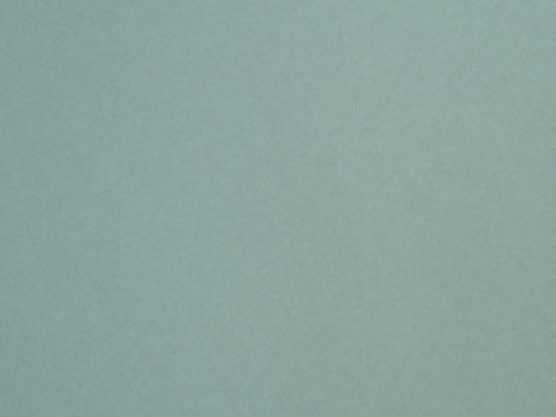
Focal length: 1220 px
**Estimate how far from the lens the spot at <315, 76> is. Report lengths in cm.**
~23.5 centimeters

**Measure the straight-line distance from the spot at <65, 38> to the spot at <485, 250>. Report lengths in cm.**
~9.4 centimeters

**How much distance separates the camera from the spot at <100, 93> (cm)?**
~23.4 centimeters

**Which is the far one, the spot at <485, 250> or the spot at <172, 33>?**
the spot at <172, 33>

